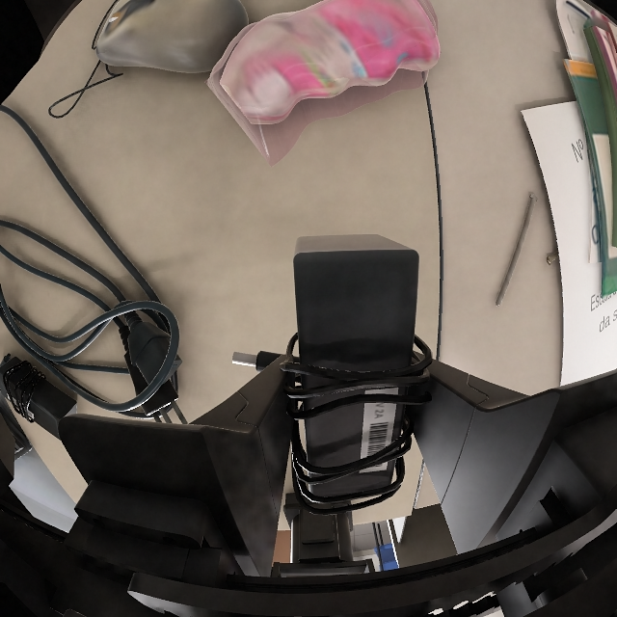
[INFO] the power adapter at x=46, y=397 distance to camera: 7.8 inches
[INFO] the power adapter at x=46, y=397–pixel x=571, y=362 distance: 19.6 inches
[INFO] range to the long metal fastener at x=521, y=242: 7.0 inches
